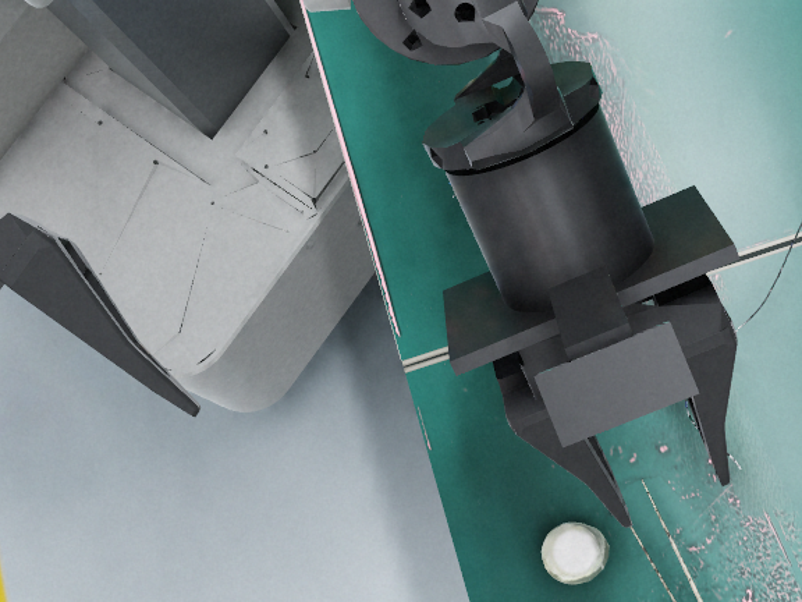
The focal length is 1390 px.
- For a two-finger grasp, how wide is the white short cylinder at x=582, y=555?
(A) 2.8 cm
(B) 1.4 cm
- A
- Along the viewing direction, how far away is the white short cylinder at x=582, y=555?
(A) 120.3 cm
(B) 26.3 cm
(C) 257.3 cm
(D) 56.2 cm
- D
